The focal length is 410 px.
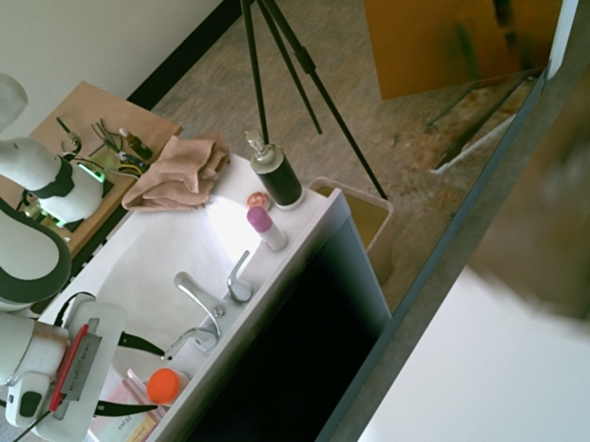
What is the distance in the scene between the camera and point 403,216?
1735mm

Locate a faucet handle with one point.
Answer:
(242, 294)

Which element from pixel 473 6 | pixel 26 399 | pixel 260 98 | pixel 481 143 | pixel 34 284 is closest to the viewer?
pixel 34 284

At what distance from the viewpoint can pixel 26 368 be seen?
0.529m

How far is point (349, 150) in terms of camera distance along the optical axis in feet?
6.587

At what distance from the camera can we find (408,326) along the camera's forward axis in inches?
59.28

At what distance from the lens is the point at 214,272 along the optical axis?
971mm

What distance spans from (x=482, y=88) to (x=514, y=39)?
0.791 feet

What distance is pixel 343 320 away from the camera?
1038 mm

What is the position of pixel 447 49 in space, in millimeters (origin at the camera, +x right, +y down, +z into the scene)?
(683, -765, 1820)

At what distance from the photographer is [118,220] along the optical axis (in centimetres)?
112.3

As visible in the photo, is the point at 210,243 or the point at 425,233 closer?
the point at 210,243

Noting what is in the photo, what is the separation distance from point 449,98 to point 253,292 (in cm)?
163.9

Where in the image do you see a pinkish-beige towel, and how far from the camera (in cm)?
(170, 180), 94.5 cm

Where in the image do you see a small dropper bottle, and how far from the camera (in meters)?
[137, 145], 1.096 meters

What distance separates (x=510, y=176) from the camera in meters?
1.672

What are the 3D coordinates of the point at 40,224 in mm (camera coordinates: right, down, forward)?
(-329, 5, 527)

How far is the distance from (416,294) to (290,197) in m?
0.903

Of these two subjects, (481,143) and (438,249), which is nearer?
(438,249)

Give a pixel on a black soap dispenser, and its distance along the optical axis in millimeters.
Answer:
(279, 179), 757 millimeters

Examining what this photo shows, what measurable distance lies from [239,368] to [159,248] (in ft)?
1.232
